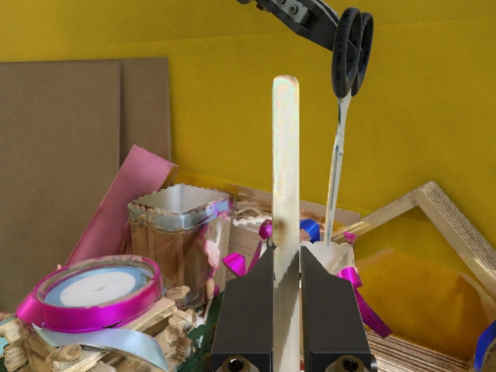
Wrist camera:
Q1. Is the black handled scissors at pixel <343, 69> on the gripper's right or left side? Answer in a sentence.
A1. In this image, the black handled scissors at pixel <343, 69> sits on the gripper's right.

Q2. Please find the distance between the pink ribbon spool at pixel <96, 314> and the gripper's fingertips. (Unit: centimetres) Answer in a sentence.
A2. Right now, the pink ribbon spool at pixel <96, 314> is 22.5 cm from the gripper tips.

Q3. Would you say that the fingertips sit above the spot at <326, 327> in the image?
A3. Yes.

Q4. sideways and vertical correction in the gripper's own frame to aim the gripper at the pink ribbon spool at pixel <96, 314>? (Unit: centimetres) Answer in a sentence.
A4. The in-plane displacement from the gripper axis to the pink ribbon spool at pixel <96, 314> amounts to 14.4 cm to the left and 12.3 cm down.

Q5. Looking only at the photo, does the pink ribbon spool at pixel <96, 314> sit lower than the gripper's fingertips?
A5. Yes.

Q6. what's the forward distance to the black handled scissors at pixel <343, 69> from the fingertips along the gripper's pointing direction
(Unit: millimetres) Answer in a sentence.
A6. For the fingertips to be even with the black handled scissors at pixel <343, 69>, the arm must advance 96 mm.

